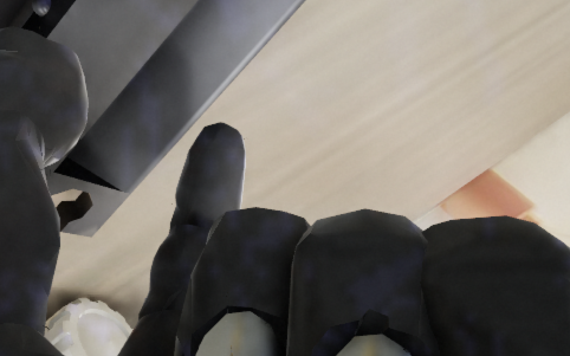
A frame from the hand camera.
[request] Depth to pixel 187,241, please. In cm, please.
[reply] It's roughly 12.2 cm from the lens.
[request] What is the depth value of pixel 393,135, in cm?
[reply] Approximately 30.0 cm.
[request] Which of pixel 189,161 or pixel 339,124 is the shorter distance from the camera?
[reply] The closer one is pixel 189,161.
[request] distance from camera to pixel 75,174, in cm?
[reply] 15.0 cm from the camera.
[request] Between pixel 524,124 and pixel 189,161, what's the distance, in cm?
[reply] ~38.4 cm
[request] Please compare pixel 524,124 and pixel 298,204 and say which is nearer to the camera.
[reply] Pixel 298,204 is in front.
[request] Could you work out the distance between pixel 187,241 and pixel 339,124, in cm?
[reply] Somewhere around 15.3 cm.
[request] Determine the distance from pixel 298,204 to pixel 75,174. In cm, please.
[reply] ~16.5 cm
